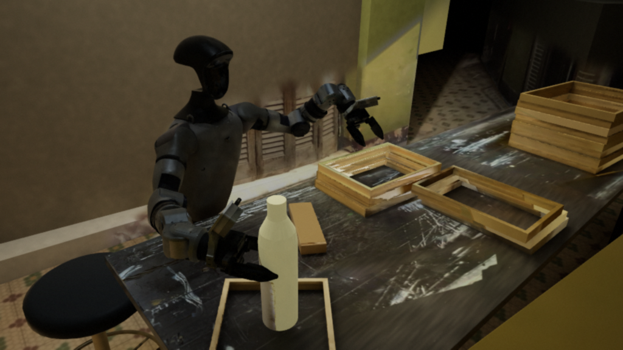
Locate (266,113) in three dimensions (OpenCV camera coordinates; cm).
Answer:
(-13.4, -18.0, 124.4)

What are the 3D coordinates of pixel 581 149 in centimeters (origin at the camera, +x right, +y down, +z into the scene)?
(92.0, -8.8, 143.8)

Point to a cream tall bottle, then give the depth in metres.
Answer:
(274,313), 0.705 metres

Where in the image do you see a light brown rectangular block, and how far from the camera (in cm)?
[311,225], 103.0 cm

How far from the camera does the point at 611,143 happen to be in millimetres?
1408

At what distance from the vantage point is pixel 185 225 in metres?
0.712

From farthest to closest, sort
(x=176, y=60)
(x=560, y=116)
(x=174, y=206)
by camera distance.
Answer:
(x=560, y=116) → (x=176, y=60) → (x=174, y=206)

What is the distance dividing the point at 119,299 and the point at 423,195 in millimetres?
888

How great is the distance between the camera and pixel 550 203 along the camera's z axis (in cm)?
107.0

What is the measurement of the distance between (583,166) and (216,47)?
1268 mm

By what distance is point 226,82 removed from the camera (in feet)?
3.544

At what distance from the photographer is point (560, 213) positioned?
1.056 metres

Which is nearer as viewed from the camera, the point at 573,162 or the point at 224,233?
the point at 224,233

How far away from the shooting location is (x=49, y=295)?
3.904 ft

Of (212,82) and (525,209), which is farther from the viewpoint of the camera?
(525,209)

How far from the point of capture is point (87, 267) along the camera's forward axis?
1303 mm

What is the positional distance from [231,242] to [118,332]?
121.7cm

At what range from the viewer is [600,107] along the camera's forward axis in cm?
172.1

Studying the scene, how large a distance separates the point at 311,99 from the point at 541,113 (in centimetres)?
85.7
